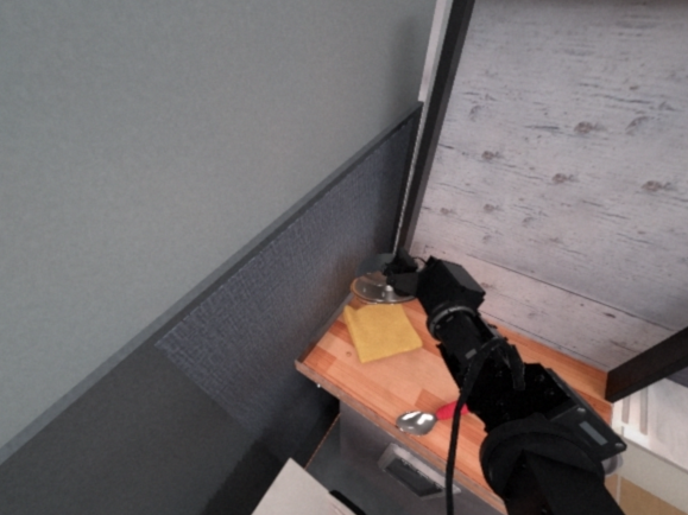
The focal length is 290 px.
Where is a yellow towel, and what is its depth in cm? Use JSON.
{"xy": [364, 325], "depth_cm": 50.3}
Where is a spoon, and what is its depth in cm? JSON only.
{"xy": [427, 423], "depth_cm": 40.7}
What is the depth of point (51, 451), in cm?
19.0
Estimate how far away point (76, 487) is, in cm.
22.0
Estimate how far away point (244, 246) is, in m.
0.270
